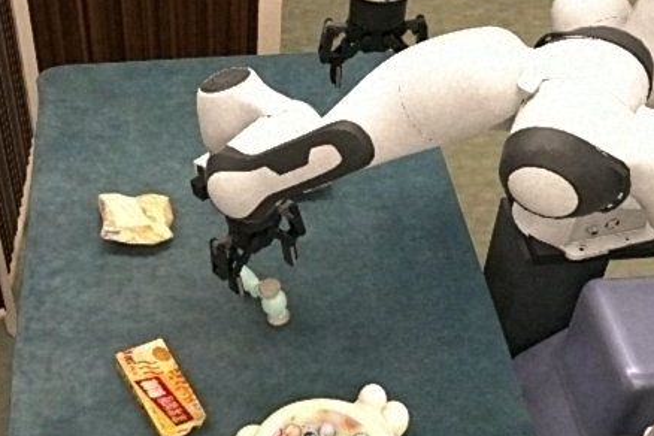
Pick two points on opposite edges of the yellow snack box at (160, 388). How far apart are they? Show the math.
True size ≈ 7.3 cm
Opposite edges: (137, 402), (183, 376)
Size in pixels = √((183 - 137)² + (402 - 376)²) = 53 px
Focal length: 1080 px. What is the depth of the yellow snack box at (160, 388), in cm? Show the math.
Depth = focal length · true size / size in pixels = 1080 · 7.3 / 53 = 148.8 cm
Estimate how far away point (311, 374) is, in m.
1.550
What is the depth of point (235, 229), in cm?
147.7
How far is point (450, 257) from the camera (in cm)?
170.6
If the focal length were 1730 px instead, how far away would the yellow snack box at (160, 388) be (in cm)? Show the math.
Depth = focal length · true size / size in pixels = 1730 · 7.3 / 53 = 238.3 cm
